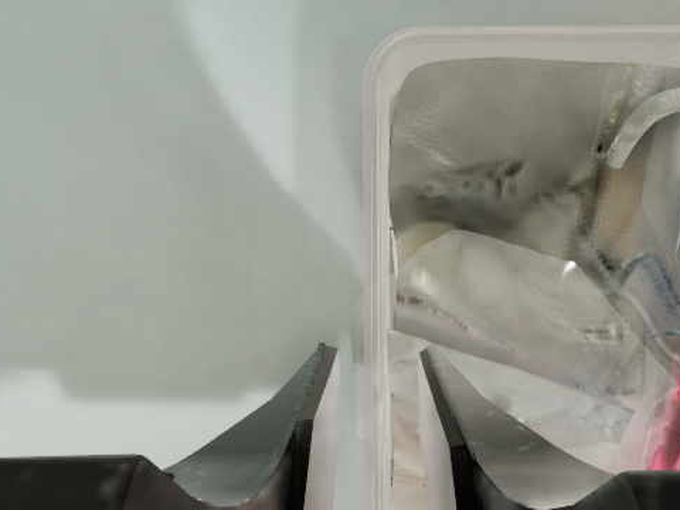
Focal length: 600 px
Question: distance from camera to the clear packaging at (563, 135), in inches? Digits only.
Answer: 5.7

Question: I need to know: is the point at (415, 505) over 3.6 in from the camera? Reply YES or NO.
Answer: YES

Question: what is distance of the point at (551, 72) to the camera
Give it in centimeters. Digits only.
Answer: 14.3

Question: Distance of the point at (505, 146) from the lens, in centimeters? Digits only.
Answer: 14.5

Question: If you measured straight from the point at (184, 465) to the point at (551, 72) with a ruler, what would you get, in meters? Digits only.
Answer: 0.120

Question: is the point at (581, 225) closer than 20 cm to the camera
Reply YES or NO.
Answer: YES

